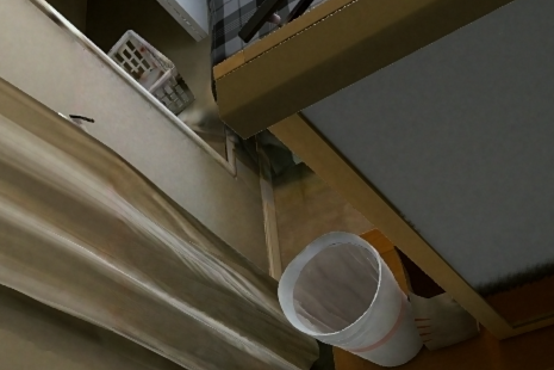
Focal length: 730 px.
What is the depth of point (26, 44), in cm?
226.3
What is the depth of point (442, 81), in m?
0.856
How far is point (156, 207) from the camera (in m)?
2.245
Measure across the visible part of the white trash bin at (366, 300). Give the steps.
True size ≈ 20.7 cm
Opposite edges: (320, 341), (390, 270)
Apparent size = √((390 - 320)² + (341 - 270)²) = 100 px
